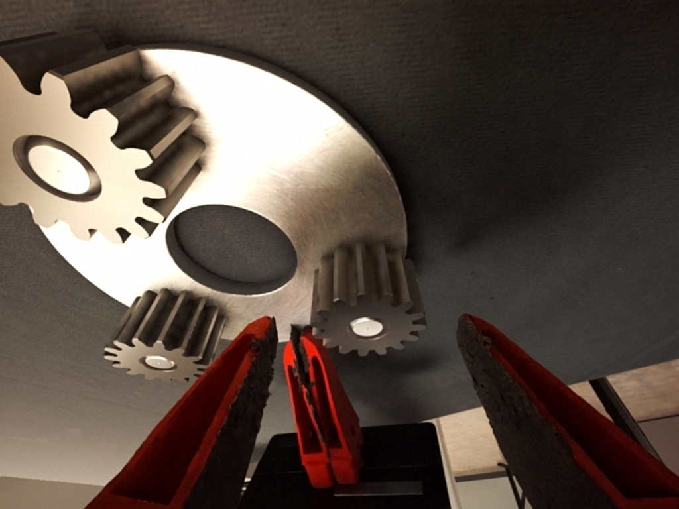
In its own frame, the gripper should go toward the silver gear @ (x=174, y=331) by 0.079 m to the left and 0.016 m down.
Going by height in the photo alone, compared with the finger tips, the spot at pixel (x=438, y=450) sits lower.
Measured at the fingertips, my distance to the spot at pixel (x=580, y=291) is 0.118 m.
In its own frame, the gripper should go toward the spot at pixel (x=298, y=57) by 0.020 m to the left and 0.080 m up.
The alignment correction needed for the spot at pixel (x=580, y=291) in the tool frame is 0.110 m to the right and 0.013 m down.
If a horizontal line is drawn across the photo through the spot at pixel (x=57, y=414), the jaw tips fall above it.
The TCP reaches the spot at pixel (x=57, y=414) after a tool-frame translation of 0.285 m to the left, 0.193 m down and 0.099 m forward.
